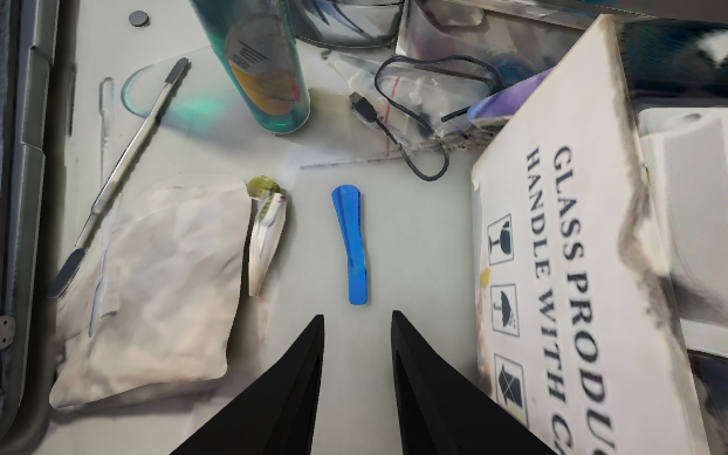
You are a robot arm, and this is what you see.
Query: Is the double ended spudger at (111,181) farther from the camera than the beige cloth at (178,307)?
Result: Yep
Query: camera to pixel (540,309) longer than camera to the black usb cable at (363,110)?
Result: Nope
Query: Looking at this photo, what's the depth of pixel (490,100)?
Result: It's roughly 14.8 centimetres from the lens.
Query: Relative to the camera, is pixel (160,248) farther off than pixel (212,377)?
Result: Yep
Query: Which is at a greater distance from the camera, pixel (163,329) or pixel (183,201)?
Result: Pixel (183,201) is the more distant one.
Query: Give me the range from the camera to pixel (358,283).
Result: About 14.9 centimetres from the camera.
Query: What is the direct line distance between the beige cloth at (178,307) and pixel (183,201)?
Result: The distance is about 6.2 centimetres.
